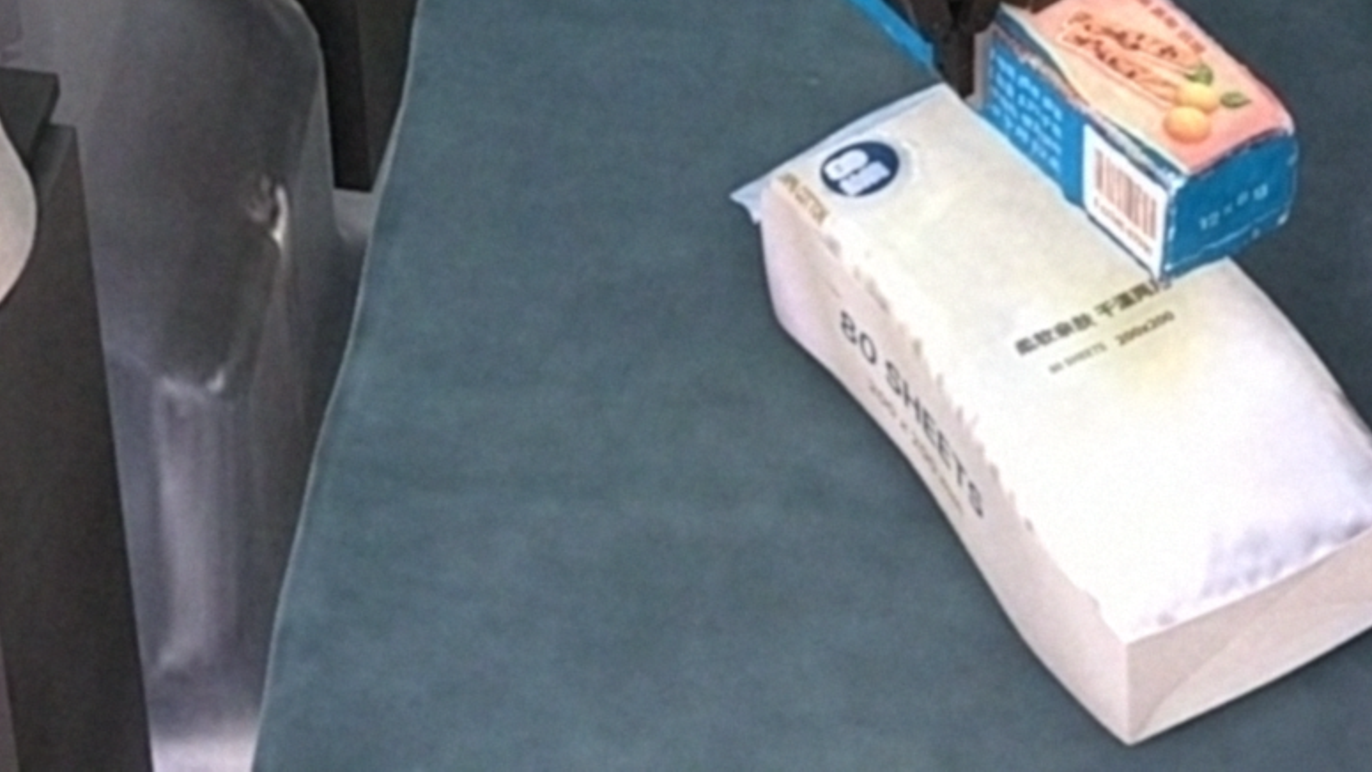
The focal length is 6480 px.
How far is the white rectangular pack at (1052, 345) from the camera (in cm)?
220.3
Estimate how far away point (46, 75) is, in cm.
230.6
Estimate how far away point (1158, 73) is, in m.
2.069
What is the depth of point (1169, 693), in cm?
208.1
